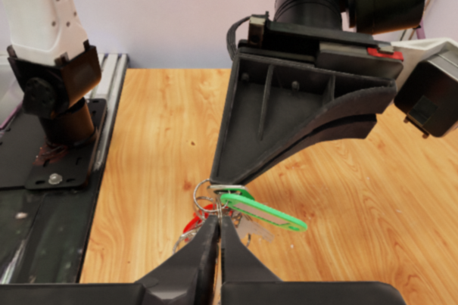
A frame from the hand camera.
Query: Relative to where the hand is now, is pixel (58,203) left or right?
Result: Left.
Query: Relative to where the hand is now, is pixel (121,276) left or right?
Result: Left.
Query: What advance is still needed to bring the fingertips level with pixel (58,203)?
Result: 14.0 cm.
